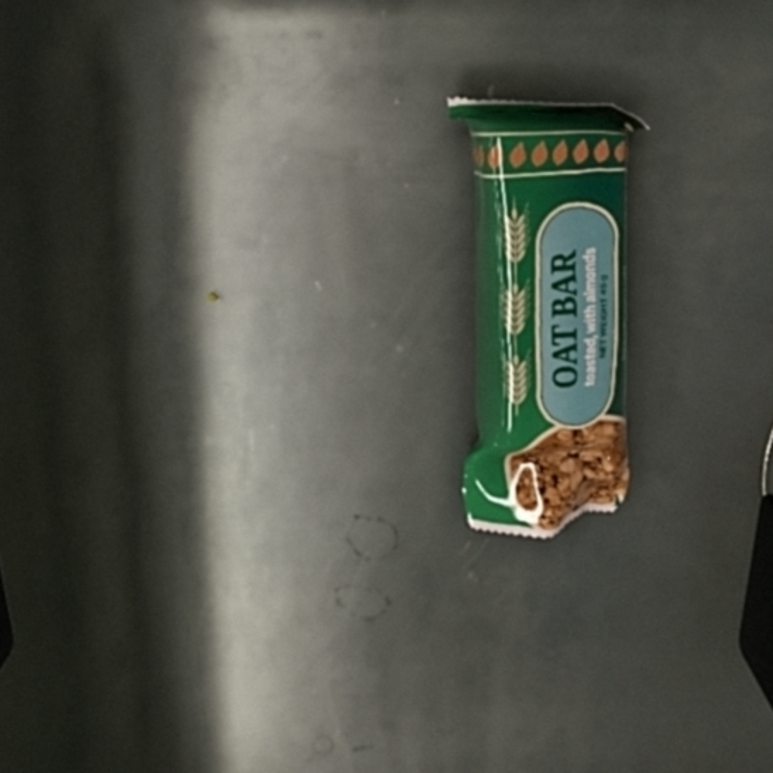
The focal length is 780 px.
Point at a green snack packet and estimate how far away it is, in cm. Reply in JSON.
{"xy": [559, 474], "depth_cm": 24.0}
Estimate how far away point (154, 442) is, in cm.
24.4
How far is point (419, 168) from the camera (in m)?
0.237
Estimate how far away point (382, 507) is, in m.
0.255
